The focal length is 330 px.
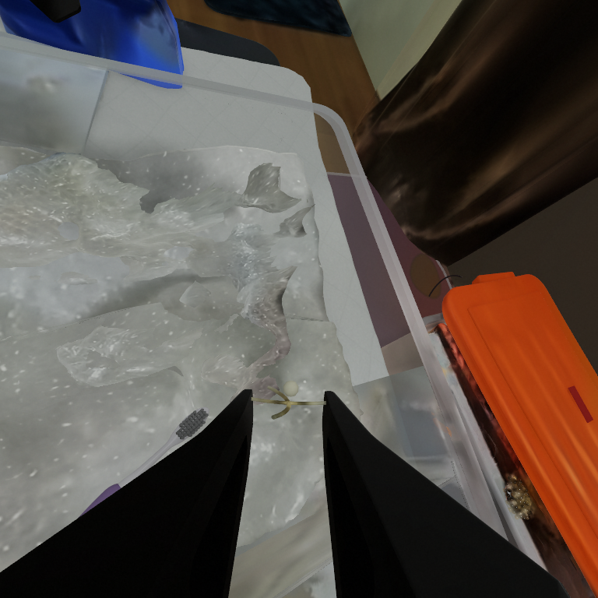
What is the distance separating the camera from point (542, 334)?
609 millimetres

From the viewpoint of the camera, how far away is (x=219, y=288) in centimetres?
30.8

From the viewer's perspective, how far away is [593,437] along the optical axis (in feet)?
1.808

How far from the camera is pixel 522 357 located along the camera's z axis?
557 millimetres

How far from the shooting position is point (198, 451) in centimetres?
6.8

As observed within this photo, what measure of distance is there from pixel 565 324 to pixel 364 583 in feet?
2.576

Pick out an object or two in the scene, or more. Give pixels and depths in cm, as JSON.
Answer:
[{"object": "small off-white disc", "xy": [293, 390], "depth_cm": 10.3}]

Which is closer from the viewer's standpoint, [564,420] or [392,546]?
[392,546]

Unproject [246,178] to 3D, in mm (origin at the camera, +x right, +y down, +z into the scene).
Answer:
(-54, -124, 339)

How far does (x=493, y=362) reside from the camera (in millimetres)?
524

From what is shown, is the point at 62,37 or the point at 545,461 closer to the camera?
the point at 62,37

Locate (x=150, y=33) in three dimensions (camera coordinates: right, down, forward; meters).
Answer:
(-0.163, -0.291, 0.361)

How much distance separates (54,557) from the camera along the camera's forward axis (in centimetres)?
4.1

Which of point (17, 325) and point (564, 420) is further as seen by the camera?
point (564, 420)

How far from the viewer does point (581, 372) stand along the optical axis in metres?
0.613

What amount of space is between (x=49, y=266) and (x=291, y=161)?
250 millimetres

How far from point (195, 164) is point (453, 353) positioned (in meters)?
0.502

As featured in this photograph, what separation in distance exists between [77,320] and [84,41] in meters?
0.326
